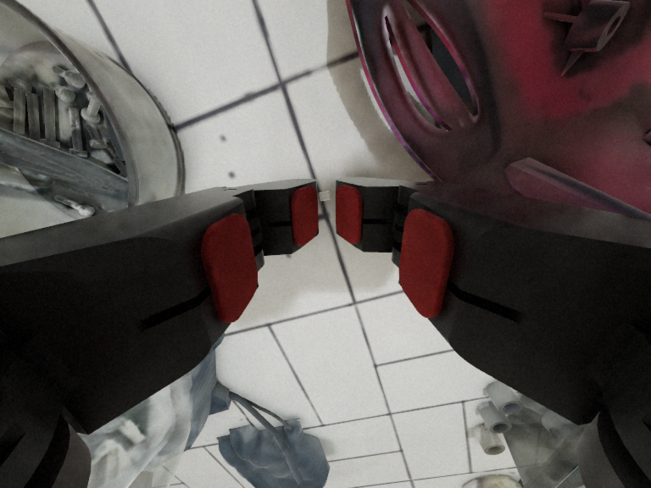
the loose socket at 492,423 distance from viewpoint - 26.4 cm
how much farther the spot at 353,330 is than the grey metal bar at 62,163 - 9.3 cm
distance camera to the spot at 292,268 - 20.7 cm
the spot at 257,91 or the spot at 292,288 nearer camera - The spot at 257,91
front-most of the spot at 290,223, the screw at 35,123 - The spot at 290,223
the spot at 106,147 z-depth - 16.4 cm
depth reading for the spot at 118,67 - 13.2 cm
